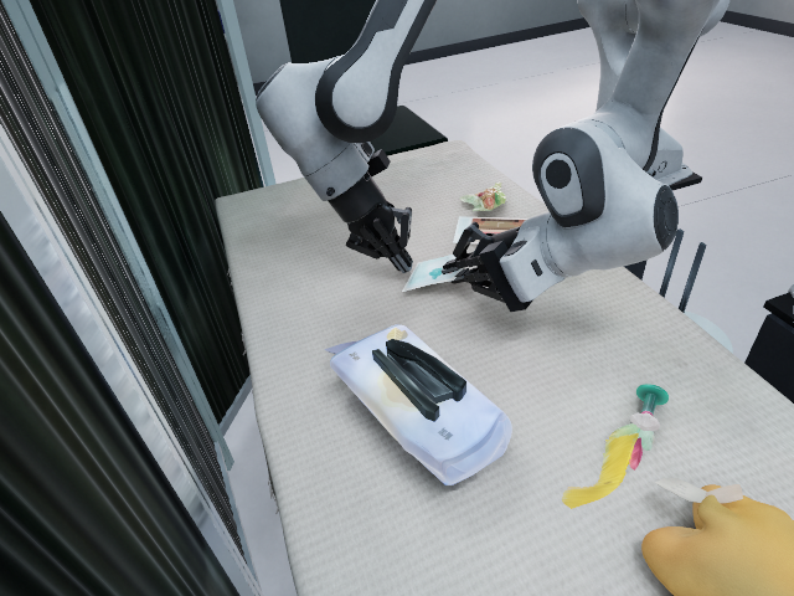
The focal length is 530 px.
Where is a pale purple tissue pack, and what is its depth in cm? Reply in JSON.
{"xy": [450, 458], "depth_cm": 54.3}
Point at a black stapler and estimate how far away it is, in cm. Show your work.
Pixel: (413, 369)
Edge pixels: (400, 389), (436, 357)
Apparent size = √((436 - 400)² + (389 - 357)²) = 48 px
True size ≈ 5.7 cm
Distance from the camera = focal length × true size / apparent size = 530 × 5.7 / 48 = 62.9 cm
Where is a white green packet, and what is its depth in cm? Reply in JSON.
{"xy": [426, 270], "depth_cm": 87.3}
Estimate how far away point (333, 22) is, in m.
2.00
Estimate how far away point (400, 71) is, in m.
0.64
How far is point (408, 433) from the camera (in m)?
0.57
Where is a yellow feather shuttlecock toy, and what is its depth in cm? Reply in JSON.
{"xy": [617, 457], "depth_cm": 59.9}
